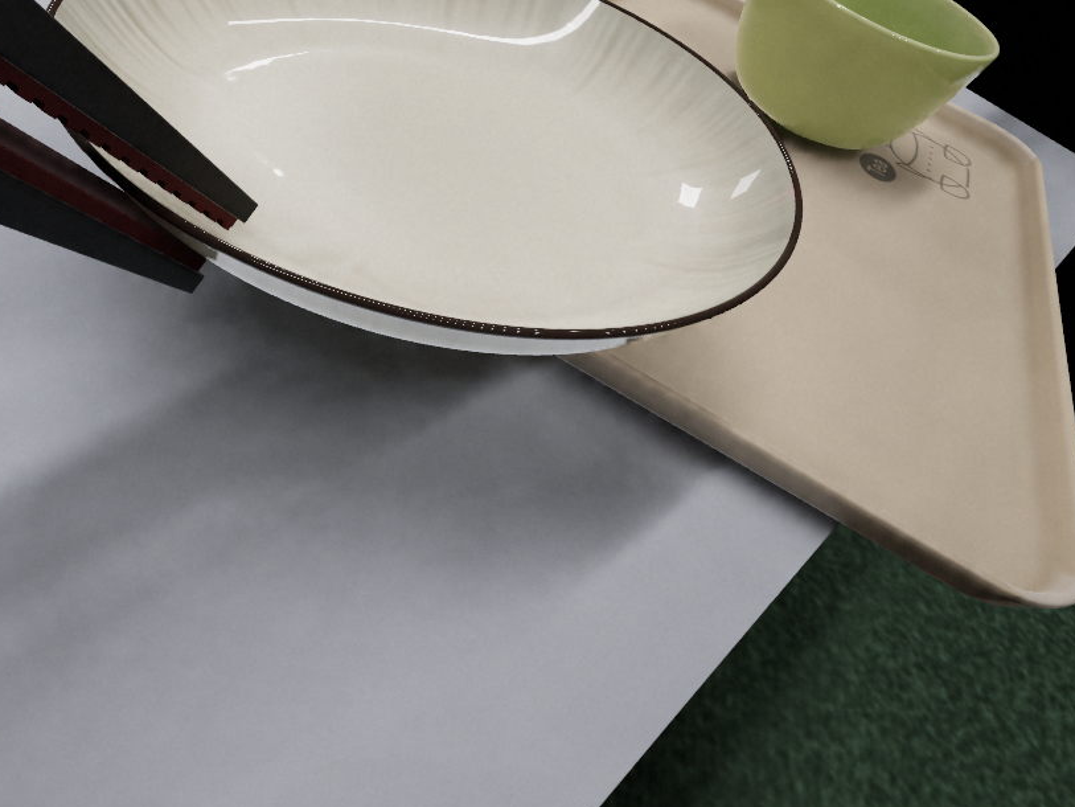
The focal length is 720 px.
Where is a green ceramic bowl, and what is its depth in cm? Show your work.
Location: (832, 21)
Edge pixels: (745, 0), (948, 101)
Size in pixels = √((948 - 745)² + (101 - 0)²) = 227 px
Real size ≈ 10.6 cm
Depth = focal length × real size / size in pixels = 720 × 10.6 / 227 = 33.6 cm
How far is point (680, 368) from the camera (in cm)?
23.7
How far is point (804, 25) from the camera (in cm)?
32.5
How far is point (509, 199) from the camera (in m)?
0.193
